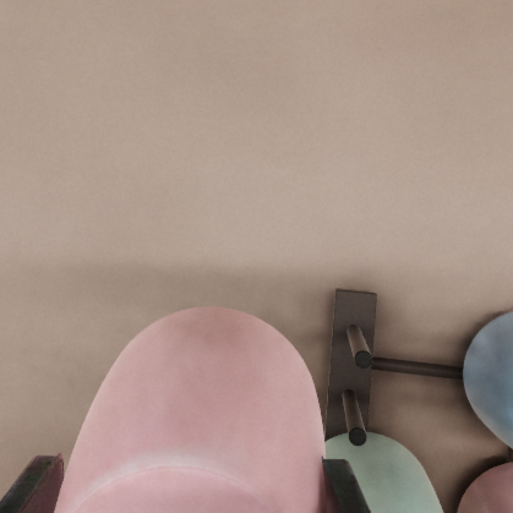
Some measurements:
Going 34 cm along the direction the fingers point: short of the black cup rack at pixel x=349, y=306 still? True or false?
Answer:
false
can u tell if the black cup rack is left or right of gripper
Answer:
right
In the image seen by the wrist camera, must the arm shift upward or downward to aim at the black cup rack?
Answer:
up
